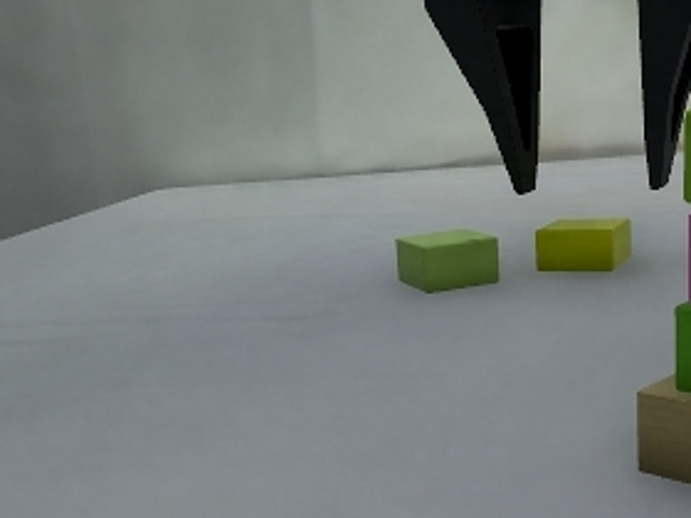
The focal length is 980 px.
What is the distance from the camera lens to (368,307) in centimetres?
32.0

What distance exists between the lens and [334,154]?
0.84m

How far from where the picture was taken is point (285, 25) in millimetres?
831

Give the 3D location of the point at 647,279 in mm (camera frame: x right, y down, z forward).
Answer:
(101, 7, 322)

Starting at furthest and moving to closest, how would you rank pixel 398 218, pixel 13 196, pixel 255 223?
pixel 13 196, pixel 255 223, pixel 398 218

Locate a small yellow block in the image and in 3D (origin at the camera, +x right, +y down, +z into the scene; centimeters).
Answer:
(595, 247), at (8.8, -0.4, 34.0)

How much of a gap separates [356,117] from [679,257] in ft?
1.66

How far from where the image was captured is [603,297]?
0.30 m

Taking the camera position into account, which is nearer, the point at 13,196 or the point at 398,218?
the point at 398,218

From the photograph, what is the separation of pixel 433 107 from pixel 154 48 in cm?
24.7

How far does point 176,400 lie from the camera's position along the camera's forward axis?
23.5 centimetres

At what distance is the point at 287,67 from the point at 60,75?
0.21 metres

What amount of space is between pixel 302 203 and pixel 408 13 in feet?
0.77

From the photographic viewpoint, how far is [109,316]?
0.34 metres

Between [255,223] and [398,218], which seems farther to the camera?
[255,223]

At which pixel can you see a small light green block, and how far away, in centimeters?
(438, 255), 33.0 centimeters

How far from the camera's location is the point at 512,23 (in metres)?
0.35

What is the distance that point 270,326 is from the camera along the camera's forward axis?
305 millimetres

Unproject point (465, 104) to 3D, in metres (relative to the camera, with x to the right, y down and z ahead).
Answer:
(0.098, -0.124, 0.810)
